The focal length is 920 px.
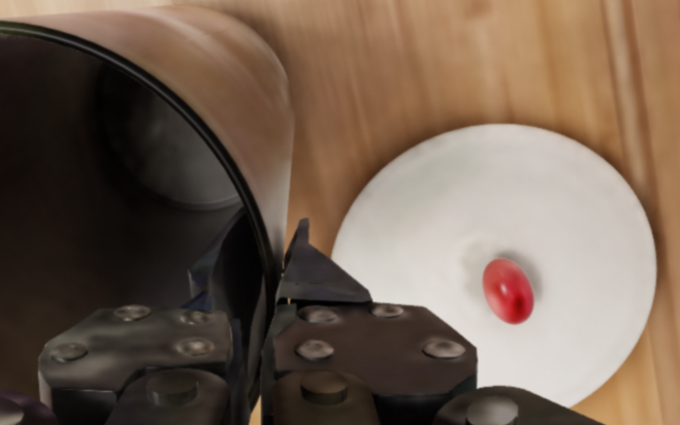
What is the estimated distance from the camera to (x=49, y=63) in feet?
0.819

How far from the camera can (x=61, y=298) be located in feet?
0.778

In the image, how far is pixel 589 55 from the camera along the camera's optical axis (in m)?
0.308

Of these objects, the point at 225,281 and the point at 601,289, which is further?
the point at 601,289

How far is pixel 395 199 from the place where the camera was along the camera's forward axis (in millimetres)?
315

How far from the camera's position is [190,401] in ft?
0.331

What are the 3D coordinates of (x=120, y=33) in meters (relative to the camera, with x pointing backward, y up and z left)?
(-0.163, 0.032, 0.039)

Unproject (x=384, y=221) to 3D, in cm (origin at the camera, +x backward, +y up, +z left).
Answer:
(-31.7, -0.3, -1.5)

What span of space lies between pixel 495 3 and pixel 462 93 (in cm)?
3.1

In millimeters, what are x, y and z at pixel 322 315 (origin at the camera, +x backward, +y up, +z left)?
(-122, -14, 2)

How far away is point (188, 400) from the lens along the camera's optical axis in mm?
101

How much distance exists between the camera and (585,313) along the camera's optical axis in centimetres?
32.5

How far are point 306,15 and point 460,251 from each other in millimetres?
96

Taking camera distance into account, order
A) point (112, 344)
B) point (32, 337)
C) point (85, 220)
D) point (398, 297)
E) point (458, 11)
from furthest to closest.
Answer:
1. point (398, 297)
2. point (458, 11)
3. point (85, 220)
4. point (32, 337)
5. point (112, 344)

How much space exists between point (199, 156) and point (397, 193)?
69 millimetres

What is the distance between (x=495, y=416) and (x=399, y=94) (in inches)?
8.89

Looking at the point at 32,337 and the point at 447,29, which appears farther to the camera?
the point at 447,29

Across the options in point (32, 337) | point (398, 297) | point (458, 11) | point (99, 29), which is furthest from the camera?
point (398, 297)

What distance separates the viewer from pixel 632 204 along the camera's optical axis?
312 millimetres

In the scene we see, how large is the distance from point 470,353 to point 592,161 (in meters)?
0.210

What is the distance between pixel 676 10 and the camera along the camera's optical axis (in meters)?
0.303

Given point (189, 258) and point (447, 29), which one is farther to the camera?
point (447, 29)

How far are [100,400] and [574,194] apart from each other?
235mm
